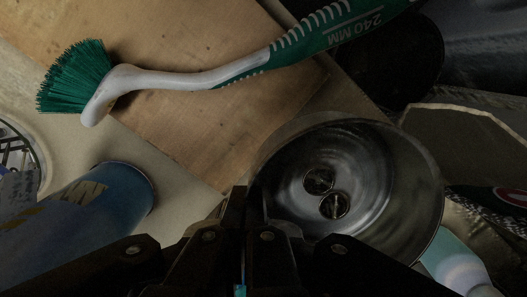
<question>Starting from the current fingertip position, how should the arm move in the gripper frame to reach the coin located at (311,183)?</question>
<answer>3.3 cm right, 0.4 cm up and 1.6 cm forward.</answer>
